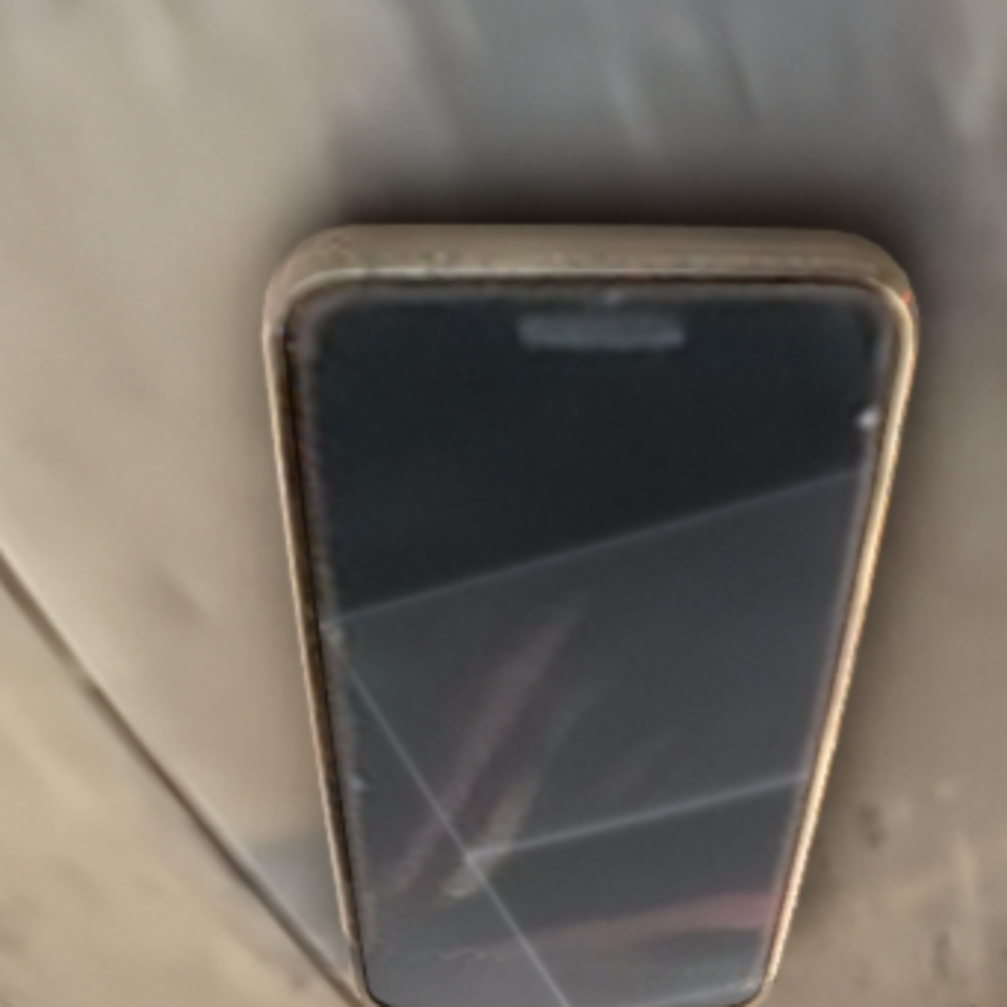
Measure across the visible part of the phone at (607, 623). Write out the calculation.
Actual size ≈ 7.5 cm
Edges: (298, 623), (861, 623)
Size in the image = 861 − 298 = 563 px
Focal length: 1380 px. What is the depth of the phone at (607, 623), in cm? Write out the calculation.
Depth = focal length × actual size ÷ size in the image = 1380 × 7.5 ÷ 563 = 18.4 cm
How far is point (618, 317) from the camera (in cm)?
15.4
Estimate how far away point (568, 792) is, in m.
0.202
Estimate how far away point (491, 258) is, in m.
0.150
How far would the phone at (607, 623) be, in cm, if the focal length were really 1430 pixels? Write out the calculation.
Depth = focal length × actual size ÷ size in the image = 1430 × 7.5 ÷ 563 = 19.0 cm
